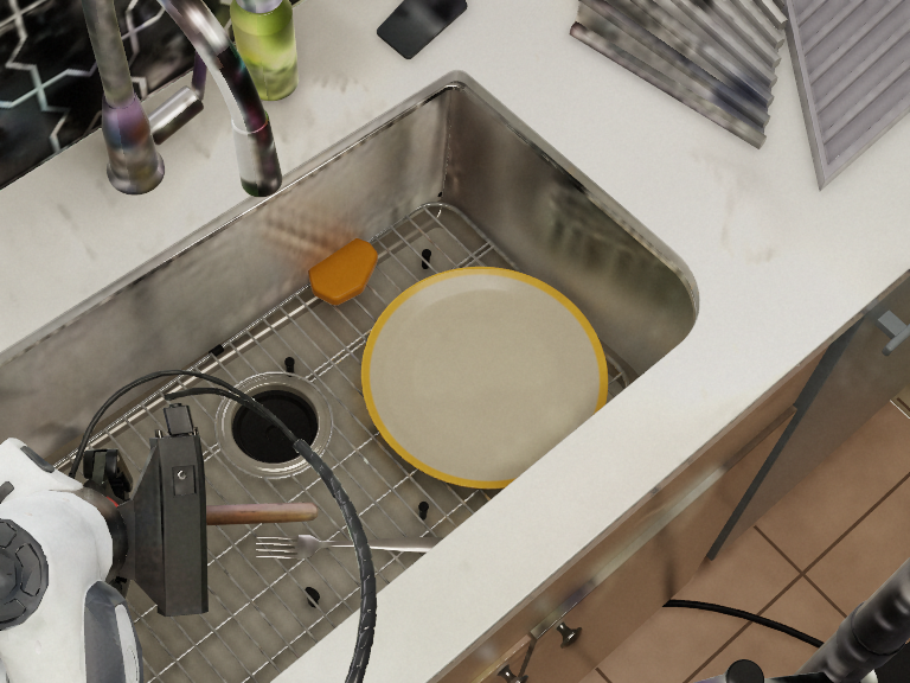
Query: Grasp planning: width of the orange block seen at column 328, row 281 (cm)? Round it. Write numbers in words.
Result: six centimetres
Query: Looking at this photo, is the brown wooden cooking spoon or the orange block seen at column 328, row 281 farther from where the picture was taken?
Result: the orange block
